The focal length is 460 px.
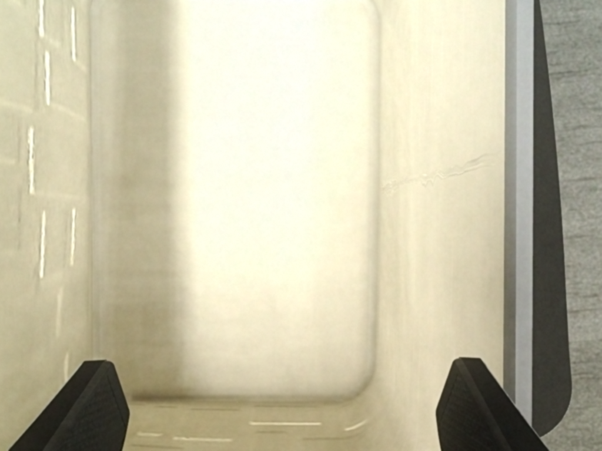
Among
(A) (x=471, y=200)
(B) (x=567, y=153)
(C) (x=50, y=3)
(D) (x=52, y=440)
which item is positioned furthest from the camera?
(B) (x=567, y=153)

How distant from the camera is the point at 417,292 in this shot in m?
0.240

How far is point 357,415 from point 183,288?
152 millimetres

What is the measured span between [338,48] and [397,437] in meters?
0.261

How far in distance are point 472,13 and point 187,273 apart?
252mm

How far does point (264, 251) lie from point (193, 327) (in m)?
0.077

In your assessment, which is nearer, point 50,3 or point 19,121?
point 19,121

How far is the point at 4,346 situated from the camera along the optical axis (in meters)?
0.248

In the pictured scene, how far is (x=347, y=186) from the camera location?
33.9 cm

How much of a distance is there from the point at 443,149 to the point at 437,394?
10.8 centimetres

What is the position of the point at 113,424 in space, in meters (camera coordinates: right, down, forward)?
(-0.040, 0.043, 0.100)

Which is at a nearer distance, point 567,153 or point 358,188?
point 358,188

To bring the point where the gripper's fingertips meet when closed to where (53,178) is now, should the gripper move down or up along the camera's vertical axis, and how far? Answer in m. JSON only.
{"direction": "up", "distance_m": 0.064}

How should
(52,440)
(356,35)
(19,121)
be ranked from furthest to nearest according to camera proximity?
(356,35) → (19,121) → (52,440)

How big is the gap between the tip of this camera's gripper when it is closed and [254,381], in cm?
25.5

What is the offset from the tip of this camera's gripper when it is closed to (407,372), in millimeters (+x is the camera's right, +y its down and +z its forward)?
(63, 47, 153)

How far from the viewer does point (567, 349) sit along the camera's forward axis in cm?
34.5

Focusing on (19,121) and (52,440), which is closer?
(52,440)

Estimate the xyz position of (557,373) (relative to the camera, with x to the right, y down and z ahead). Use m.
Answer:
(0.191, 0.111, 0.345)

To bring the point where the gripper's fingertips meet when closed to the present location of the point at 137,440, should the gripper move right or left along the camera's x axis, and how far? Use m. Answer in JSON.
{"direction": "left", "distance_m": 0.098}

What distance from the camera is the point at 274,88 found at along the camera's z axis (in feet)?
1.110

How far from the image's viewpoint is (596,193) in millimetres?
1081

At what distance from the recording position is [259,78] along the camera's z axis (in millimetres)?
338

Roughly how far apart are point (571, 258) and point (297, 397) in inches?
38.53

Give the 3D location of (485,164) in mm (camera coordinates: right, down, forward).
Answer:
(64, -21, 160)

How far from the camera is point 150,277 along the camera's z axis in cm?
34.2

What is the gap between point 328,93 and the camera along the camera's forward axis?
0.338 m
